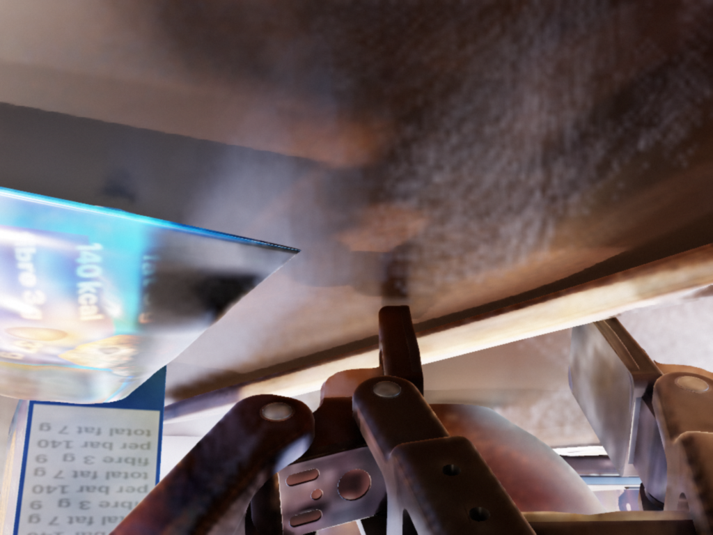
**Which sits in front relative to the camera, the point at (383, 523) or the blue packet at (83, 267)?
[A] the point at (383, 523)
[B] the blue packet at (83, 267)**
[B] the blue packet at (83, 267)

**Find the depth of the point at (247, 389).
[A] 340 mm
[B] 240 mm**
[B] 240 mm

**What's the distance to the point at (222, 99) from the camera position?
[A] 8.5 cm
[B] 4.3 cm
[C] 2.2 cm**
[A] 8.5 cm

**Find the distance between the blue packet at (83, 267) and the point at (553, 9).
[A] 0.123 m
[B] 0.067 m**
[B] 0.067 m

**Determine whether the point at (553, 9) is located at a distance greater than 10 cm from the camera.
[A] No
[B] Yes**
[A] No

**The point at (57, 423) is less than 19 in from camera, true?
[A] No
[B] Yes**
[B] Yes

